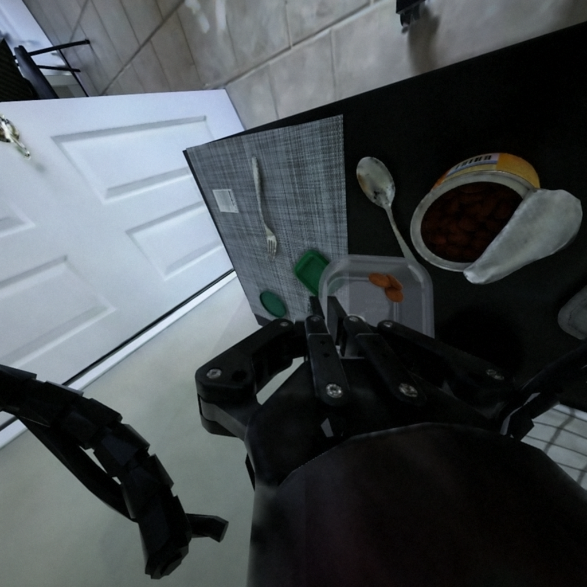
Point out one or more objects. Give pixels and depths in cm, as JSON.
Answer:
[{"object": "can", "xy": [529, 235], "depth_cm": 15.4}, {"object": "silver spoon", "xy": [380, 194], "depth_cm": 26.1}, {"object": "silver fork", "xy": [269, 237], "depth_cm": 42.5}, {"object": "green round lid", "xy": [267, 302], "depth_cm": 58.9}]

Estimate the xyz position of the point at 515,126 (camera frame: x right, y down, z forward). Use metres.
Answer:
(0.177, -0.133, 0.174)

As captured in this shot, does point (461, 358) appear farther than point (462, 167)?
No

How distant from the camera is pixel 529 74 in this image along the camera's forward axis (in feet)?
0.513

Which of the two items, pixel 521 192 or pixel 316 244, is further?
pixel 316 244

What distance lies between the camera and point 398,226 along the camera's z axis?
273 mm

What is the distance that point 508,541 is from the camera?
2.6 cm

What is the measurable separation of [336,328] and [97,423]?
11.7 cm

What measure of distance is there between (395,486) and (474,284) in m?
0.306

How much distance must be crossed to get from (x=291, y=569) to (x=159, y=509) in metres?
0.053

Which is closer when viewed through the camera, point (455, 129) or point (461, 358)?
point (461, 358)

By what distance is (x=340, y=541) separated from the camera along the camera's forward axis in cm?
3.1

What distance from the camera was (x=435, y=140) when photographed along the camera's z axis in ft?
0.675

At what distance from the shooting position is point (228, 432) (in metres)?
0.086

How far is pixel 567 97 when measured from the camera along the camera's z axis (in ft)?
0.501

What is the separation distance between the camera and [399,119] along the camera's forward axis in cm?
21.3

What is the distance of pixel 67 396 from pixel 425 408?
11.9cm

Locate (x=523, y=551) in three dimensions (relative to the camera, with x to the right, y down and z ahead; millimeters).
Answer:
(27, 30, 26)
